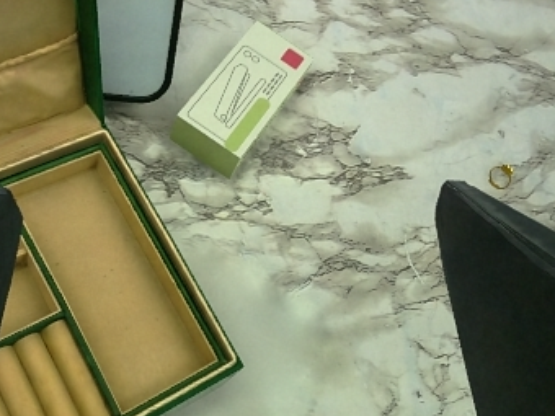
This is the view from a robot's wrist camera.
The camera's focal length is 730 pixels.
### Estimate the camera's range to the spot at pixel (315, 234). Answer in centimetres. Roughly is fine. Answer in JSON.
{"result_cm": 54}

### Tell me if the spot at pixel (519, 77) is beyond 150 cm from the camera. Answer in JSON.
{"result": false}

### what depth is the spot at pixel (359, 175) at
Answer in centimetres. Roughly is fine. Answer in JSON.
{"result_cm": 57}

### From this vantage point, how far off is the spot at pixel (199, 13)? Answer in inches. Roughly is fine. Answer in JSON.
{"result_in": 23}

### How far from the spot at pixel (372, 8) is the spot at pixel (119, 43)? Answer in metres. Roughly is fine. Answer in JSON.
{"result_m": 0.26}

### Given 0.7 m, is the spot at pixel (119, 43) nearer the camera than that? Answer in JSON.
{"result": true}

